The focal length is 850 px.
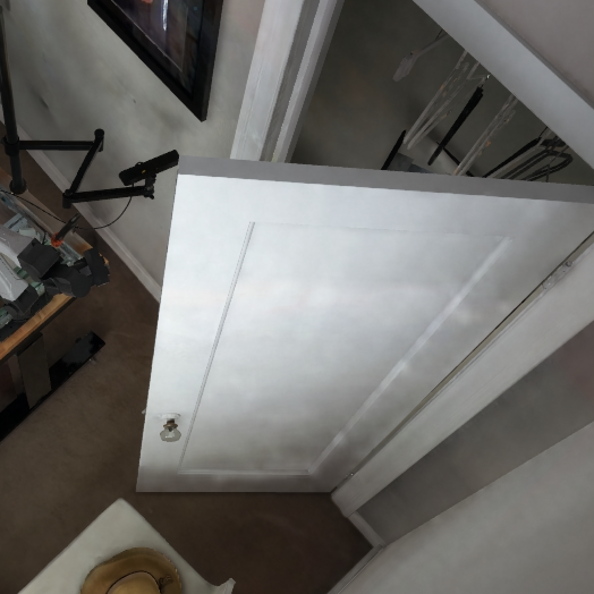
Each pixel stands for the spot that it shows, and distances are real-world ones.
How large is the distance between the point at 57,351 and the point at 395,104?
5.063 feet

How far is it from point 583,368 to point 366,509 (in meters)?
1.473

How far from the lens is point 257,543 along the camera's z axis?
3036 mm

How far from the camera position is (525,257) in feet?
5.007

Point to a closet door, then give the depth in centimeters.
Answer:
[382,287], 163.7 centimeters

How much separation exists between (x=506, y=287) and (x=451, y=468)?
2.837ft

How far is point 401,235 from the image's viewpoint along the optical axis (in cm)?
145.5

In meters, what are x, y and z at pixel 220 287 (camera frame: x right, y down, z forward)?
(-0.142, -0.018, 1.571)

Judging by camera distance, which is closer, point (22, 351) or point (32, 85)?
point (22, 351)

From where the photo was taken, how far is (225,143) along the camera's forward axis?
2271 mm

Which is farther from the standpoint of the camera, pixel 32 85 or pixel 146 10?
pixel 32 85

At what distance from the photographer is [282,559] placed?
9.937 ft

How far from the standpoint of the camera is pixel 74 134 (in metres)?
3.081

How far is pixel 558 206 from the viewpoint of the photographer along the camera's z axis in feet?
4.490

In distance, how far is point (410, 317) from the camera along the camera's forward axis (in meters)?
1.777

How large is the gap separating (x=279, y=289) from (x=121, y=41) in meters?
1.138

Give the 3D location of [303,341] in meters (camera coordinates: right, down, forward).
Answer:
(0.014, 0.099, 1.871)

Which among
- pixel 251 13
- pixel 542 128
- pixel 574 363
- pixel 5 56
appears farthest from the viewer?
pixel 542 128
